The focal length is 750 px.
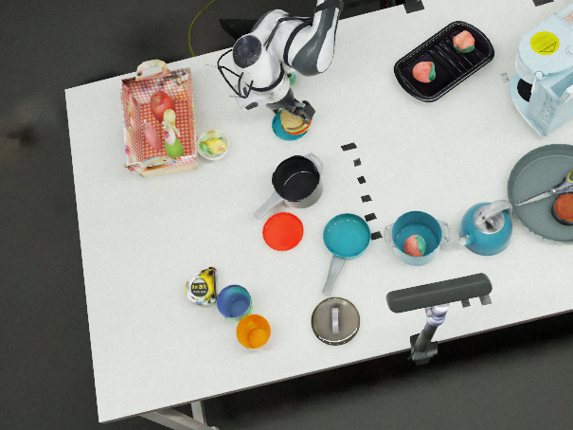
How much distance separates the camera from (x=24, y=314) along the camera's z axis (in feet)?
8.701

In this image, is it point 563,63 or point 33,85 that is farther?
point 33,85

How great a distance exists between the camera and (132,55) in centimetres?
301.3

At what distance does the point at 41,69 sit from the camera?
9.998 ft

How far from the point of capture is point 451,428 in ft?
7.579

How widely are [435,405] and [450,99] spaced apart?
1007 mm

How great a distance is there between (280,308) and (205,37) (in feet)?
5.236

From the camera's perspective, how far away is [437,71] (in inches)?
75.40

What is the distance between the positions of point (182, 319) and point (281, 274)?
10.12 inches

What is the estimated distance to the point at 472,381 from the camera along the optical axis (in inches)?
92.71

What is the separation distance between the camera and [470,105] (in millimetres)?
1868

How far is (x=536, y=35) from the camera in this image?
1.680m

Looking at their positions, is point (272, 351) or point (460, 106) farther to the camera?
point (460, 106)

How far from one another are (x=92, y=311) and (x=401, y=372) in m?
1.063

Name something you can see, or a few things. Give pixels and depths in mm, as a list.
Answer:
- pot lid (330, 330): 1691 mm
- teal kettle (468, 240): 1668 mm
- teal pot (402, 232): 1763 mm
- black pot (294, 170): 1847 mm
- gray plate (536, 166): 1779 mm
- light blue coffeemaker (565, 81): 1671 mm

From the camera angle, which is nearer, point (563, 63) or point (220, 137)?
point (563, 63)

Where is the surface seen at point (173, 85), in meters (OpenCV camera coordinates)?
(-0.293, -0.336, 1.943)

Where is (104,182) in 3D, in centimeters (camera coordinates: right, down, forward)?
(-46.8, -8.4, 192.8)
